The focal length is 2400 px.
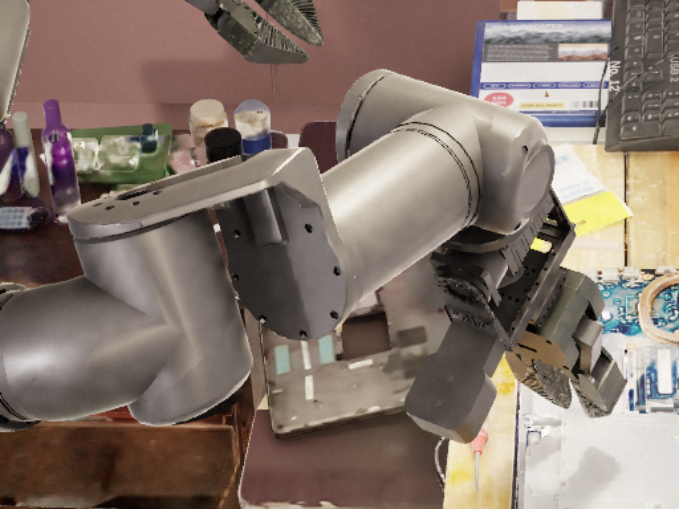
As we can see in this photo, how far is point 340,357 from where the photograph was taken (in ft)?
8.62

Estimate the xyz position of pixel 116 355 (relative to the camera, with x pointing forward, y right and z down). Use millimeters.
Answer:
(1312, -122, 55)

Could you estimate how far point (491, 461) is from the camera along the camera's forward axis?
1845 millimetres

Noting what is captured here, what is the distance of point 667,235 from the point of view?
6.765 ft

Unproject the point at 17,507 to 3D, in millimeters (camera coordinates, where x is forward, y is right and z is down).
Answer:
(3177, -425, 334)

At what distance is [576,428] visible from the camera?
6.013ft

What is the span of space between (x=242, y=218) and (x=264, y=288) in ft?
0.14

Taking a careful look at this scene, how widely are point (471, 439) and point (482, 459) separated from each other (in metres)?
0.25

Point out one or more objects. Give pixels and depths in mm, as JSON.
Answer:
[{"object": "purple bottle", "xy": [56, 178], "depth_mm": 2984}]

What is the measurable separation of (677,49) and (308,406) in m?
0.57

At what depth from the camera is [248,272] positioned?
139.0cm

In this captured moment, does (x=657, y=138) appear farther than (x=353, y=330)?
No

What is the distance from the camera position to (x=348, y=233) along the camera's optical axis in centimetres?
136.2

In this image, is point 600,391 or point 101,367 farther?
point 600,391

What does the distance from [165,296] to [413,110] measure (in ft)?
0.85

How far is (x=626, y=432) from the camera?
1.83 m

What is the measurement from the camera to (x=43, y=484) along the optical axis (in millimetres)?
3100

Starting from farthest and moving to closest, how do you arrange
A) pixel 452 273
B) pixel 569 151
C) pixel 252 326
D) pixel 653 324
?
pixel 252 326 > pixel 569 151 > pixel 653 324 > pixel 452 273
